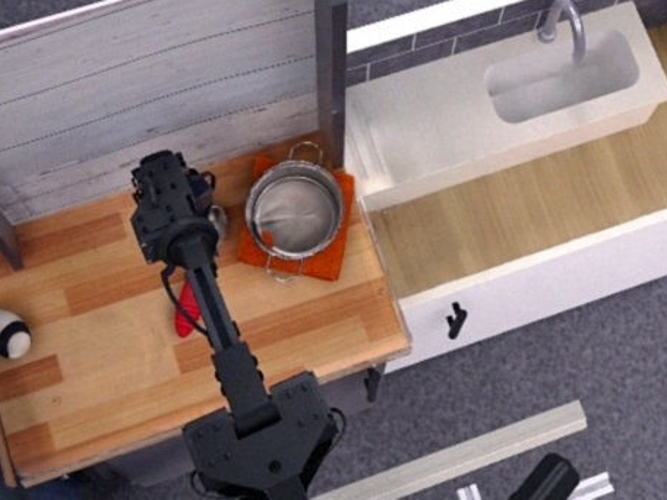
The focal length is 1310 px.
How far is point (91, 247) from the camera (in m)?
1.338
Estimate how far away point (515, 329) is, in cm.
195.8
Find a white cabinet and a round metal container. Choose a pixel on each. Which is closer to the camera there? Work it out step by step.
White cabinet: at (622, 260), depth ≈ 169.6 cm
Round metal container: at (306, 224), depth ≈ 135.6 cm
Depths: 135.6 < 169.6
Answer: round metal container
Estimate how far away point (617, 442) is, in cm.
191.8
